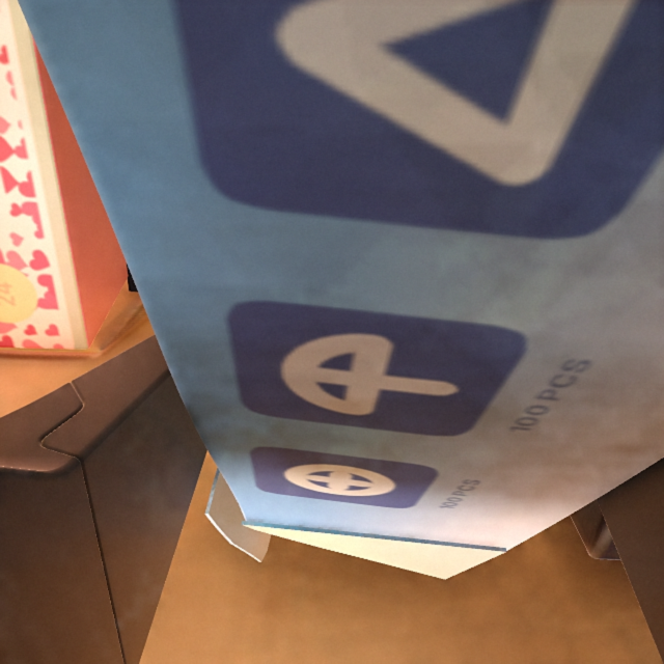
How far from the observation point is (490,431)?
2.95 inches

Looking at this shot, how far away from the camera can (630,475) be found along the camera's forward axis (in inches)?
3.31

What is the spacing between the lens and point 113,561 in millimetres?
70

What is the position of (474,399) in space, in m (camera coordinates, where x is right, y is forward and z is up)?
(0.015, 0.068, -0.007)

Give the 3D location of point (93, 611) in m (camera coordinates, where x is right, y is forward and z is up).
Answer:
(-0.025, 0.067, -0.029)

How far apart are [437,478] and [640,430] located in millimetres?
31

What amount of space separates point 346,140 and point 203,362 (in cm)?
3.5

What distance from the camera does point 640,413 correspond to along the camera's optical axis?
6.7 centimetres

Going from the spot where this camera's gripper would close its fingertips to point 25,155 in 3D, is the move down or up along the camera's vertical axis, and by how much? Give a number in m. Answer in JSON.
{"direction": "up", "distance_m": 0.069}

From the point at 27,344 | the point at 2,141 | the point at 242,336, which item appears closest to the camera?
the point at 242,336

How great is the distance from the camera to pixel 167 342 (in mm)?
63

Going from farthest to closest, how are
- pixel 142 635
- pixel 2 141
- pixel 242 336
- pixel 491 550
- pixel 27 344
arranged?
pixel 27 344
pixel 2 141
pixel 491 550
pixel 142 635
pixel 242 336

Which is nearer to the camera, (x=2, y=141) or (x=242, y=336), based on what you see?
(x=242, y=336)

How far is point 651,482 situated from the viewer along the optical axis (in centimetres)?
8.4

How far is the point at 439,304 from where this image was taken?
2.06 inches

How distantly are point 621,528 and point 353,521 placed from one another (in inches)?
2.04

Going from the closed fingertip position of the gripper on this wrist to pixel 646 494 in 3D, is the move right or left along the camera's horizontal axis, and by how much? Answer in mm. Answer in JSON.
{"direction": "right", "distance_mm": 33}

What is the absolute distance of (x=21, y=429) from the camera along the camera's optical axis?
6.6cm

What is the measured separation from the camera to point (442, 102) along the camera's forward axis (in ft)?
0.114

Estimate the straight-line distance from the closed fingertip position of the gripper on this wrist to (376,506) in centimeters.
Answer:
2.9

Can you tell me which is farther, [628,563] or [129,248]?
[628,563]

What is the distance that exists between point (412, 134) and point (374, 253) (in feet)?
0.039

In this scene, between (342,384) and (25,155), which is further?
(25,155)

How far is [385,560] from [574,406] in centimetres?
10.6

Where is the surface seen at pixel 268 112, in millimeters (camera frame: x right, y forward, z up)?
(-4, 36, 13)

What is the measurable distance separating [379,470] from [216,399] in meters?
0.030

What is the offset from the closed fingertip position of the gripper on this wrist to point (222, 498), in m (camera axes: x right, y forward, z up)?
(-0.034, 0.034, -0.036)
